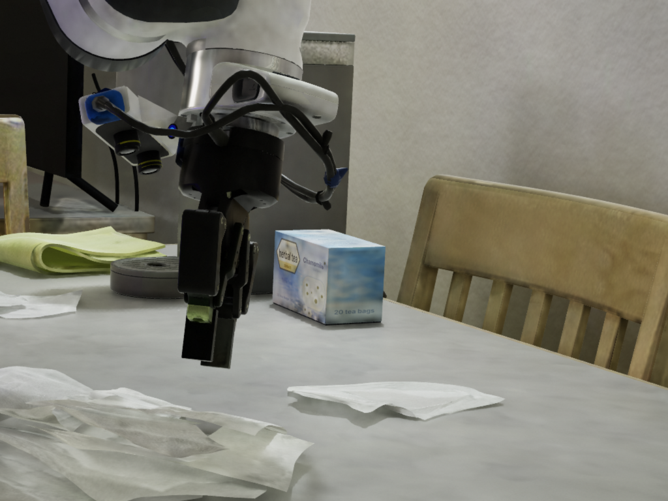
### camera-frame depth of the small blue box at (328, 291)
1.59 m

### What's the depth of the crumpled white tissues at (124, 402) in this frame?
1.14 m

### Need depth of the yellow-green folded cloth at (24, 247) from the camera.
1.81 m

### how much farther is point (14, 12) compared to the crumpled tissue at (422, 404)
1.58 m

